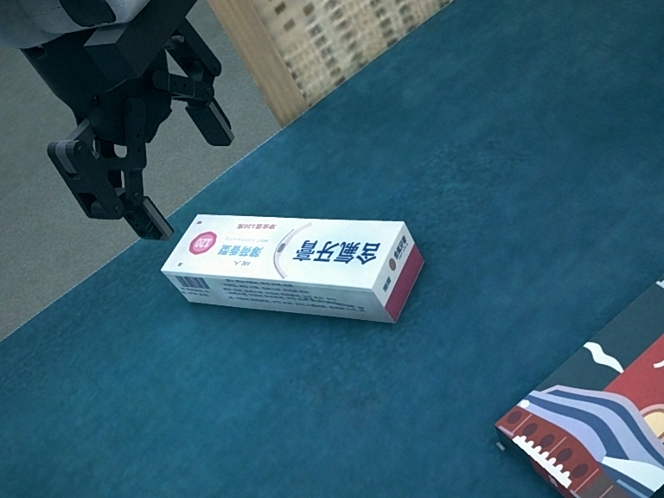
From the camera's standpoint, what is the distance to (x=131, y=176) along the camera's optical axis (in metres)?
0.643

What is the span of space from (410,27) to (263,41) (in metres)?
0.157

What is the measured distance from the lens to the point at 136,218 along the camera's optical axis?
658 millimetres

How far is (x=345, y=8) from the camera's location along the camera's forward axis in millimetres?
892

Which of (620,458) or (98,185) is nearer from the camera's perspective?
(620,458)

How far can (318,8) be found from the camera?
0.879 m

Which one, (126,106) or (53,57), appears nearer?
(53,57)

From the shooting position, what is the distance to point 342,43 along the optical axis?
908 millimetres

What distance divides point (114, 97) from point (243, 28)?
0.791 ft

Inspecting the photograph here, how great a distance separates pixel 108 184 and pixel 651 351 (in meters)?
0.341

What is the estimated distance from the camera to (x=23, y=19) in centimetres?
56.3

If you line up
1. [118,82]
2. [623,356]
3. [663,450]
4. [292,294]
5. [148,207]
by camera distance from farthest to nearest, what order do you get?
[292,294], [148,207], [118,82], [623,356], [663,450]

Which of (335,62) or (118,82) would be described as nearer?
(118,82)

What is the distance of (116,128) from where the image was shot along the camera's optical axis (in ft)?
2.070

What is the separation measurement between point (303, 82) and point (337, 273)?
28.8cm

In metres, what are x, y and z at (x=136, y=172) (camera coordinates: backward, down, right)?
(-0.645, -0.049, -0.127)

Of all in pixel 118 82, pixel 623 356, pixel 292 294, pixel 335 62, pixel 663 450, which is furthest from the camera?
pixel 335 62

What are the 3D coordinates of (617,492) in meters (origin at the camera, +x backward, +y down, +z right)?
(-0.514, 0.125, 0.147)

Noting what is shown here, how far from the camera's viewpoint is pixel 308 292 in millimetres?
690

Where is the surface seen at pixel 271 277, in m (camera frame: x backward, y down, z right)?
(-0.697, 0.020, -0.042)

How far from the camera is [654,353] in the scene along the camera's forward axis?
0.561m

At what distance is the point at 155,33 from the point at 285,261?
0.203 metres

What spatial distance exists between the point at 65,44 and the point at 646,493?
405 millimetres
